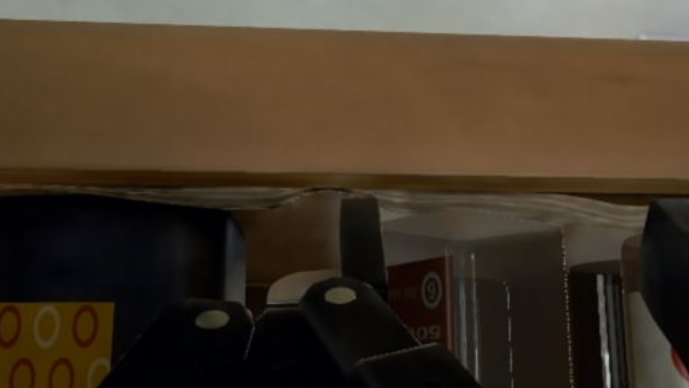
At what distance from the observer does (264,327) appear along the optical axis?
0.414ft

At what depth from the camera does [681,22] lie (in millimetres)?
583

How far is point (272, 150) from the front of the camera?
0.222m

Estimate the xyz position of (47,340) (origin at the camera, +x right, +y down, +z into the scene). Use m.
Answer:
(-0.081, 0.040, 0.232)

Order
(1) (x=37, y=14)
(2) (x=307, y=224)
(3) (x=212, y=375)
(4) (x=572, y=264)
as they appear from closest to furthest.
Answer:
(3) (x=212, y=375)
(2) (x=307, y=224)
(4) (x=572, y=264)
(1) (x=37, y=14)

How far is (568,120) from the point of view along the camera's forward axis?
0.229m

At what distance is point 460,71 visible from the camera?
0.231 m

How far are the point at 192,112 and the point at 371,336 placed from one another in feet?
0.411

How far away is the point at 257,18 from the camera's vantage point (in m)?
0.562

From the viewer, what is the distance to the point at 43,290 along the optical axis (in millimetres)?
235

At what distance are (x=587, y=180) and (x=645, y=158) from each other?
0.017 m

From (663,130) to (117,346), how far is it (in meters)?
0.162

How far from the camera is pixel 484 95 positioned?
0.753 ft

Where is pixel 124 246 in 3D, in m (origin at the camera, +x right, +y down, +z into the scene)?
(-0.062, 0.015, 0.238)

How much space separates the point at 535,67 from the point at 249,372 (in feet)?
0.479

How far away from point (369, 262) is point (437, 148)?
92 millimetres

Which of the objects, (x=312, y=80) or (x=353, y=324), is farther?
(x=312, y=80)

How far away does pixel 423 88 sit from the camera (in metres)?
0.229

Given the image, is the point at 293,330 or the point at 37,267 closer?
the point at 293,330

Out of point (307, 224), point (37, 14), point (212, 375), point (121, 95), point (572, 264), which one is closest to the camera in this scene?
point (212, 375)

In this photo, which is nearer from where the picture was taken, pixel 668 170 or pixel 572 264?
pixel 668 170

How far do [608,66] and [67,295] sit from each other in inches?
6.47

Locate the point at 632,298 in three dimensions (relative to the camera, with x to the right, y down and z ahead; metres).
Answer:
(0.108, 0.039, 0.311)
